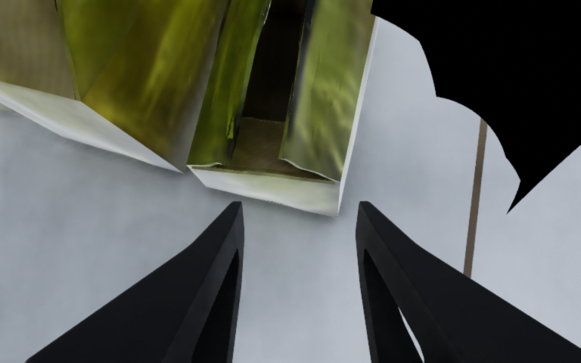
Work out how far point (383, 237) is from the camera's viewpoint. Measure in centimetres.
10 cm
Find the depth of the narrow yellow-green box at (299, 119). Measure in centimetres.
19 cm
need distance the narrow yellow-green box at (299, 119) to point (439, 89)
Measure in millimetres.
172 mm
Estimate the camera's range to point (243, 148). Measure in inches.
9 in
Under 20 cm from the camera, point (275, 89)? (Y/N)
N
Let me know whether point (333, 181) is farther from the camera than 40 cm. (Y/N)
N
